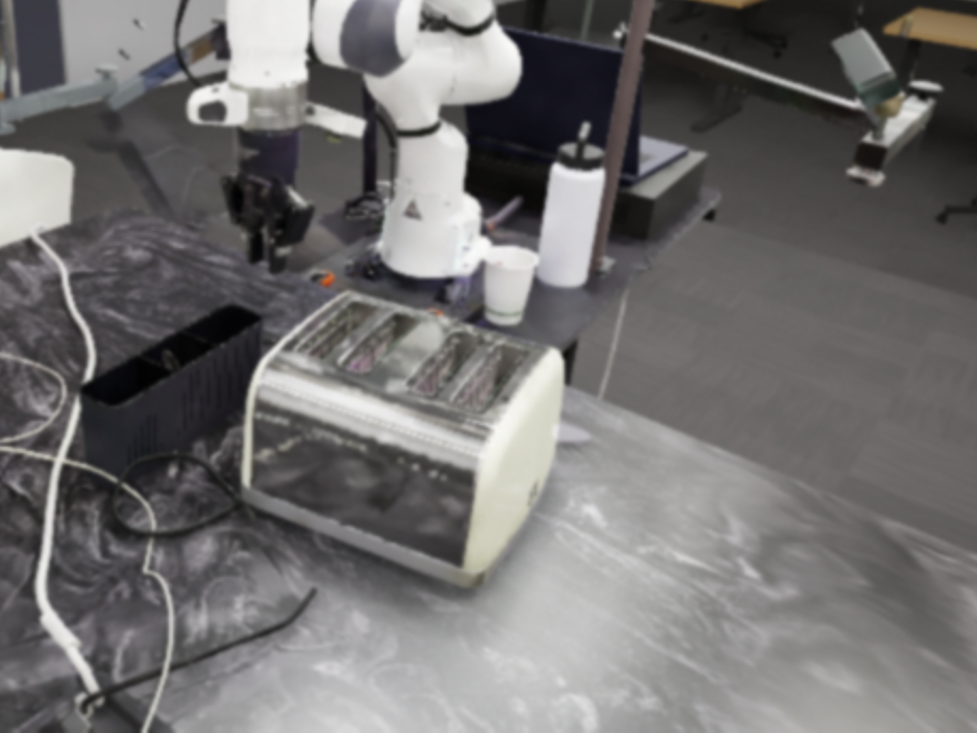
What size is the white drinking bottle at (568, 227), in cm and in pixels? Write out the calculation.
True size ~ 28.2 cm
Edge pixels: (559, 286), (586, 124)
Size in the image = sqrt((586 - 559)**2 + (286 - 124)**2) = 164 px
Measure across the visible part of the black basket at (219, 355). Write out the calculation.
True size ~ 12.0 cm
Edge pixels: (147, 348), (198, 436)
Size in the image = sqrt((198 - 147)**2 + (436 - 348)**2) = 102 px
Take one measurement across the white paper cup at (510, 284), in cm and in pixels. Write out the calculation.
True size ~ 13.2 cm
Edge pixels: (510, 245), (510, 324)
Size in the image = 324 - 245 = 79 px
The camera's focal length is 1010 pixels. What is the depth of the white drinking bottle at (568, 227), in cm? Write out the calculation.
Depth = focal length * true size / size in the image = 1010 * 28.2 / 164 = 173.7 cm
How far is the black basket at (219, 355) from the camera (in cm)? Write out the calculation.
Depth = focal length * true size / size in the image = 1010 * 12.0 / 102 = 118.8 cm
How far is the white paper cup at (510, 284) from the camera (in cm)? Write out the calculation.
Depth = focal length * true size / size in the image = 1010 * 13.2 / 79 = 168.8 cm
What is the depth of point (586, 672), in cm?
90.0
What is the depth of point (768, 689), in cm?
89.4
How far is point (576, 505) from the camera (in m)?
1.107
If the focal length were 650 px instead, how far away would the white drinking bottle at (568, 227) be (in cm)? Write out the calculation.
Depth = focal length * true size / size in the image = 650 * 28.2 / 164 = 111.8 cm
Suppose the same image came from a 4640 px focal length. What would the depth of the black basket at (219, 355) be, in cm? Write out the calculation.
Depth = focal length * true size / size in the image = 4640 * 12.0 / 102 = 545.9 cm
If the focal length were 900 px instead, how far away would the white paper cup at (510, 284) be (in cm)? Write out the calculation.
Depth = focal length * true size / size in the image = 900 * 13.2 / 79 = 150.4 cm
